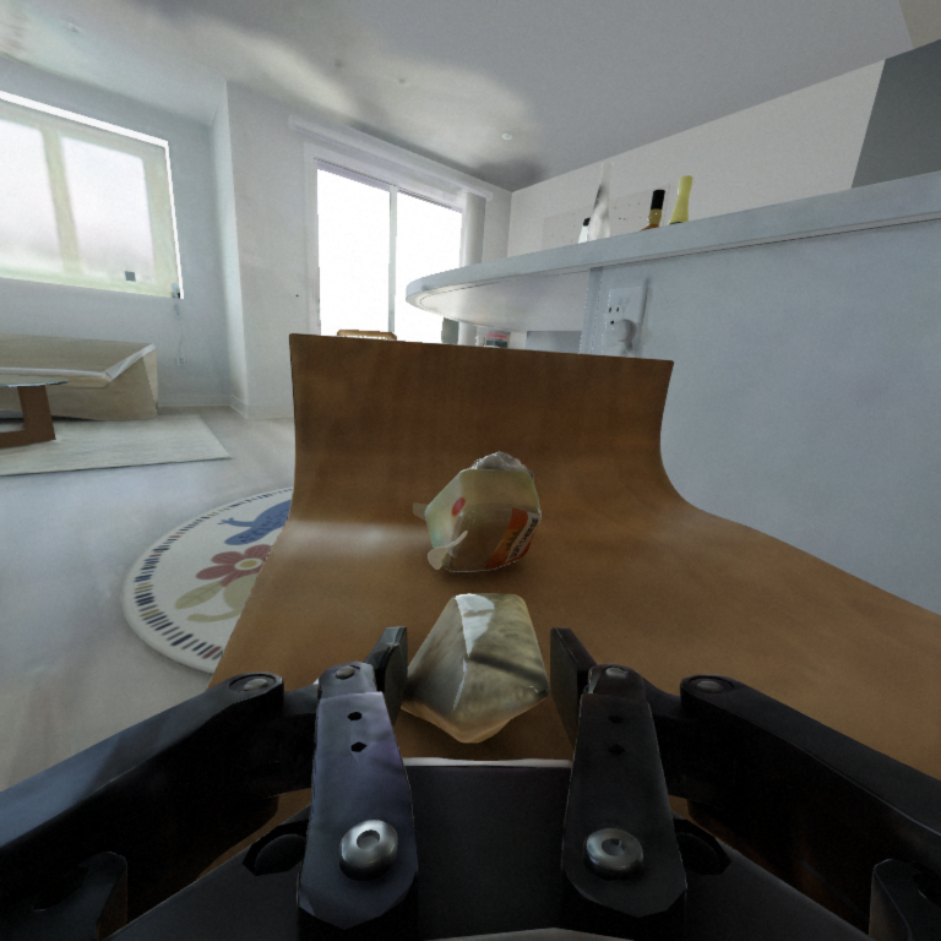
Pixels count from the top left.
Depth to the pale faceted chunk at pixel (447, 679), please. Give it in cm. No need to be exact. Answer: 11
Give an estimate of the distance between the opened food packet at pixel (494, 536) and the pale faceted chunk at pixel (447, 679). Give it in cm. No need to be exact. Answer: 11
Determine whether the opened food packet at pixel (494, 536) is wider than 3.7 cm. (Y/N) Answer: Y
